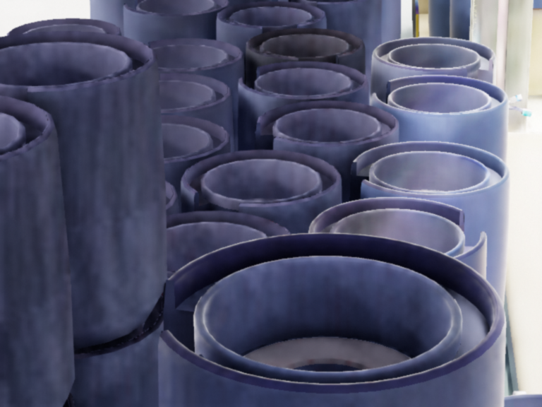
The extra depth of pixel (x=179, y=47) over pixel (x=519, y=400) is 511 millimetres.
Comparing pixel (x=532, y=145) and pixel (x=10, y=154), the smaller distance from the camera belongs to pixel (x=10, y=154).
A straight line from pixel (x=532, y=145) to pixel (x=179, y=47) would be 288 millimetres long.
A straight line from pixel (x=10, y=154) to pixel (x=519, y=400) would be 204 millimetres long.
